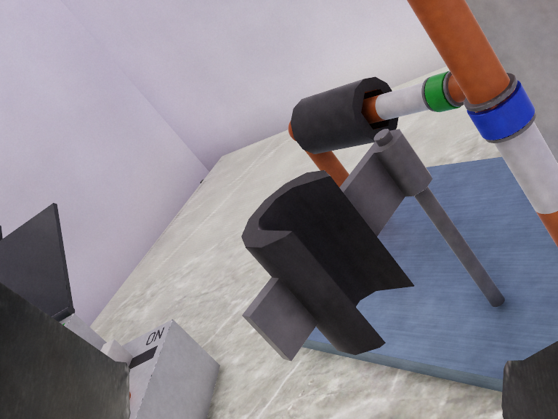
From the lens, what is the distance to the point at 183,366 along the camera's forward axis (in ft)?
1.415

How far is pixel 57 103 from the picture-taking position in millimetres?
802

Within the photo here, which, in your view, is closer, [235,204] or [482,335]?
[482,335]

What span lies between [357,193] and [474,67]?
0.080 m

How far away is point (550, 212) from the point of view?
0.780 feet

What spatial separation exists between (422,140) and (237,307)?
8.65 inches

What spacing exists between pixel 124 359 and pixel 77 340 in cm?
37.4

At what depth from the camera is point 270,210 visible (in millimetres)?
256

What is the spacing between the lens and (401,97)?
35.3 centimetres

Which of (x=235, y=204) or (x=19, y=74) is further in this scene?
(x=19, y=74)

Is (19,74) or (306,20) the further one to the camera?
(19,74)

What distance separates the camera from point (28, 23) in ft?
2.612

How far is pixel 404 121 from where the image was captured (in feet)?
1.951

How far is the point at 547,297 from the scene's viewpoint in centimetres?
30.0

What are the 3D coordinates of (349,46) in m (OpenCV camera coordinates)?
(0.078, -0.181, 0.673)

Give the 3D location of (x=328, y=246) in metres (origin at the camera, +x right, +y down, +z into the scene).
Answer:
(0.022, 0.016, 0.269)

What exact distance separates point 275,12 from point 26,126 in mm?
347
